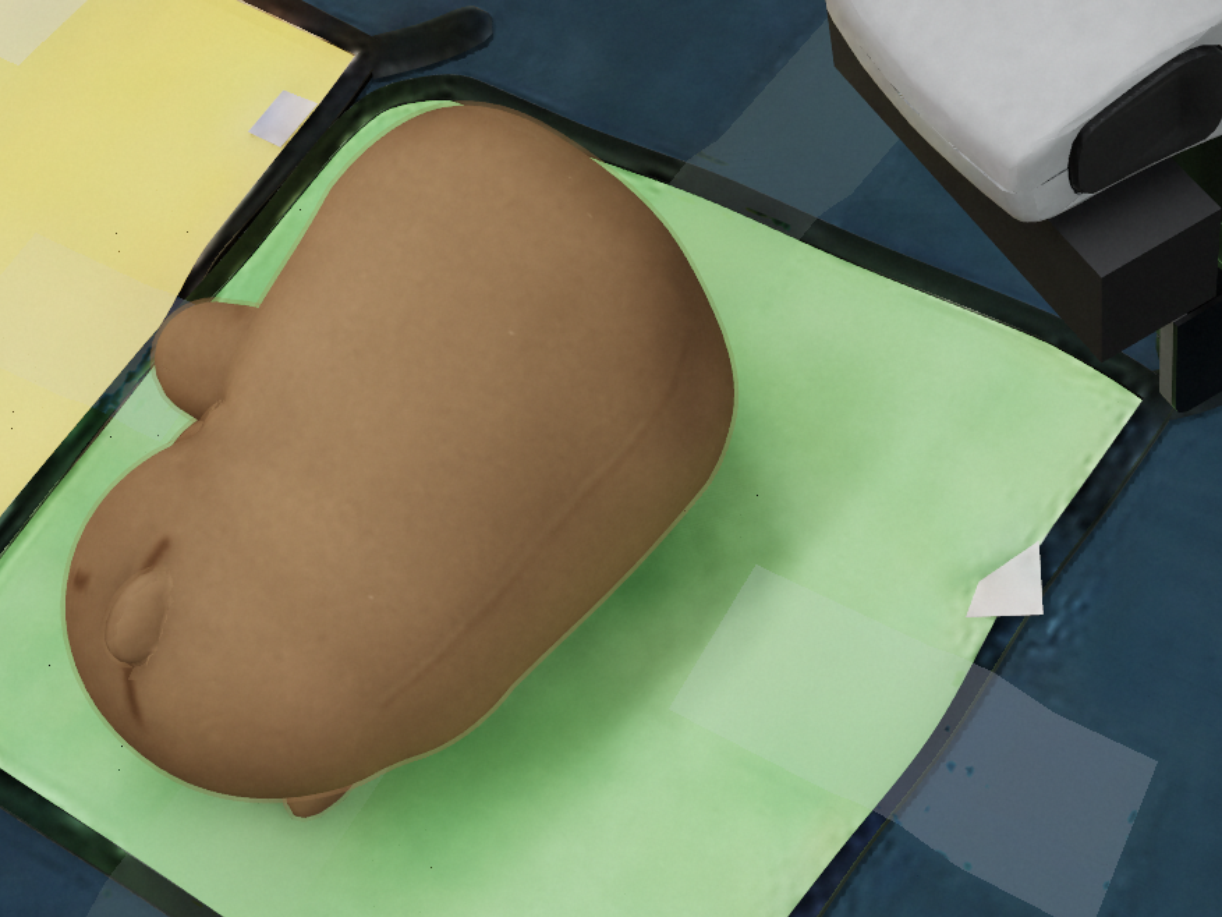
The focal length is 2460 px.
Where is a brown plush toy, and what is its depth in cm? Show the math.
Location: (244, 587)
Edge pixels: (111, 733), (646, 198)
Apparent span = √((646 - 111)² + (733 - 198)²) = 757 px
True span ≈ 20.4 cm
Depth = focal length · true span / apparent span = 2460 · 20.4 / 757 = 66.3 cm
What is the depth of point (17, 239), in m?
0.854
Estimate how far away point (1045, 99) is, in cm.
41.2
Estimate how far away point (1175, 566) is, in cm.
71.9
